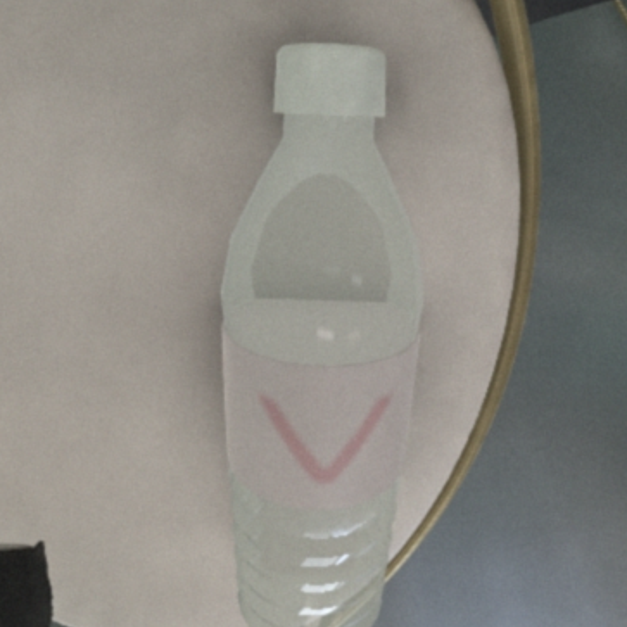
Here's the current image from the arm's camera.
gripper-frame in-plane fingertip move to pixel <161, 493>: Left: 7 cm and down: 4 cm
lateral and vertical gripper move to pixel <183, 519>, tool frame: Left: 7 cm and down: 6 cm
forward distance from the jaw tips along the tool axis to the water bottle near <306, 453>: 9 cm
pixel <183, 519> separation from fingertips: 19 cm
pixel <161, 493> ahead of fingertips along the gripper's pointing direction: 17 cm
